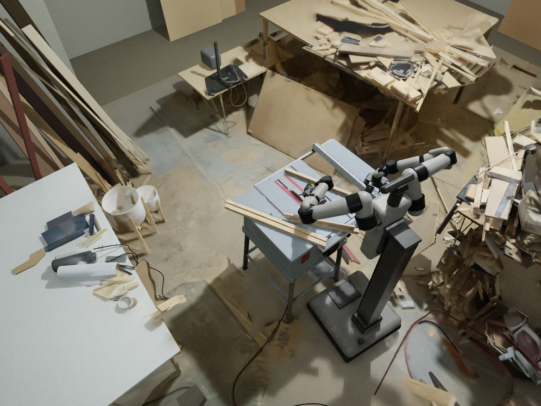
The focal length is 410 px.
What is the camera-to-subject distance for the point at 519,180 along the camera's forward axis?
92.96 inches

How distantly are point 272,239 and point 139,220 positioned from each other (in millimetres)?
1200

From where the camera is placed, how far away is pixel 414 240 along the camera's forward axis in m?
1.940

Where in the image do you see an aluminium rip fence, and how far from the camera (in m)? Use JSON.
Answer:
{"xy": [334, 162], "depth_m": 2.655}

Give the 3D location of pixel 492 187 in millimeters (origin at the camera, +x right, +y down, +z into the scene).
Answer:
(1279, -91, 2350)

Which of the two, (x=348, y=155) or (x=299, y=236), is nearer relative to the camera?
(x=299, y=236)

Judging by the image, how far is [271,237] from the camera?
2.349m

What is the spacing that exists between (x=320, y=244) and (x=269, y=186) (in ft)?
1.745

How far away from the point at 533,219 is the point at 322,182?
1.245 metres

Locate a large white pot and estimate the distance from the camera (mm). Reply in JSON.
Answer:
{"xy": [123, 208], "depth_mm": 3151}

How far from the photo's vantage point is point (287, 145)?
13.011ft

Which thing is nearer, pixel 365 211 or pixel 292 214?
pixel 365 211

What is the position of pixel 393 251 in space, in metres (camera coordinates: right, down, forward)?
(0.606, 0.241, 2.011)

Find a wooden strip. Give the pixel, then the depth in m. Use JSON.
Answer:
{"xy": [322, 237], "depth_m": 2.320}

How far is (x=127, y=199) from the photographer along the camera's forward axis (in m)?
3.140

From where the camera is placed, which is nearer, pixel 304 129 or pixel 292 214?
pixel 292 214

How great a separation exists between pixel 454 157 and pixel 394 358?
1.495 meters

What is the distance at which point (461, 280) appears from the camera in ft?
9.239

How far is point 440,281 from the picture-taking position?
2861 millimetres

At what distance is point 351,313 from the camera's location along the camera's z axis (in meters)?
2.795
